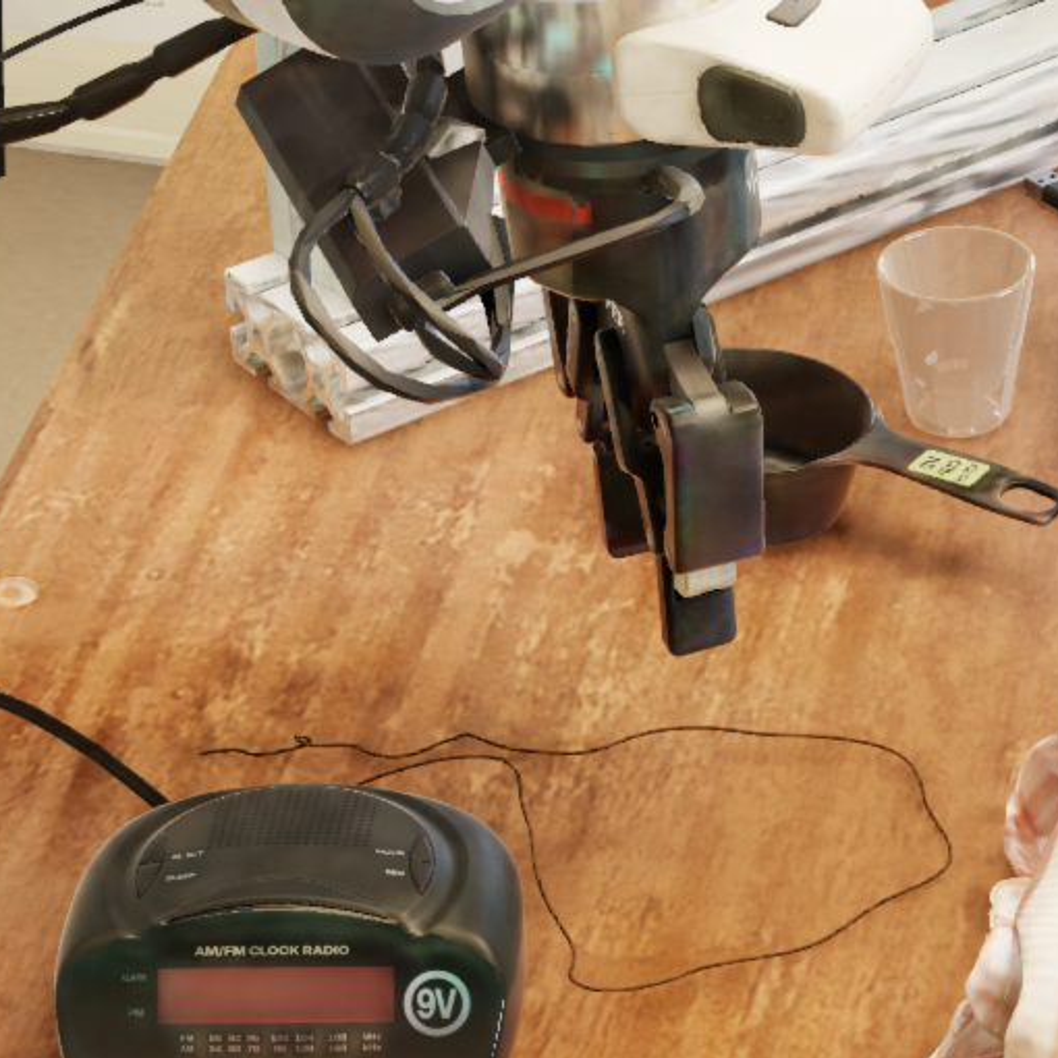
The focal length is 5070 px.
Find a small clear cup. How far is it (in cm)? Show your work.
Position in the image: (953, 362)
Edge pixels: (956, 226), (956, 437)
Size in the image = 437 - 226 = 211 px
Real size ≈ 7.3 cm
Distance = focal length × real size / size in the image = 5070 × 7.3 / 211 = 175.4 cm
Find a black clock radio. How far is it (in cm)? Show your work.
Position in the image: (187, 969)
Edge pixels: (58, 948), (526, 948)
Size in the image = 526 - 58 = 468 px
Real size ≈ 13.5 cm
Distance = focal length × real size / size in the image = 5070 × 13.5 / 468 = 146.2 cm
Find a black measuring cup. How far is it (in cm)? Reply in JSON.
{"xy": [801, 457], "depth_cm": 173.7}
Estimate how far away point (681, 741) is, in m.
1.603
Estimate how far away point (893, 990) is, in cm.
148.6
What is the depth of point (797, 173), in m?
1.840
